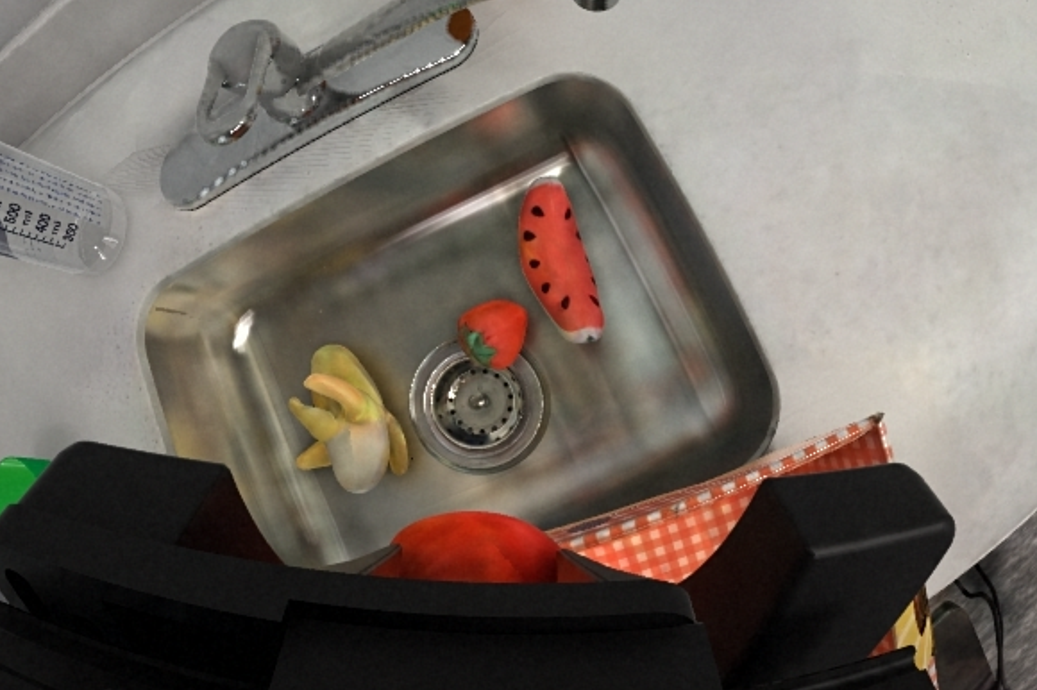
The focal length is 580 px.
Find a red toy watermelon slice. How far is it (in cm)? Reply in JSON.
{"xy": [551, 274], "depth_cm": 43.5}
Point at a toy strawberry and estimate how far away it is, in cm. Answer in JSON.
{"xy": [497, 336], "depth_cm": 43.9}
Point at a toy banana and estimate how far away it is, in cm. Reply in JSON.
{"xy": [372, 440], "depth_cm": 43.0}
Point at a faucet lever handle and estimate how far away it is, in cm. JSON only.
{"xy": [244, 63], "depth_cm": 27.5}
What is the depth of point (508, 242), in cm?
48.9
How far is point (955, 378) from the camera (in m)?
0.266
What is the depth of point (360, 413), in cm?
42.8
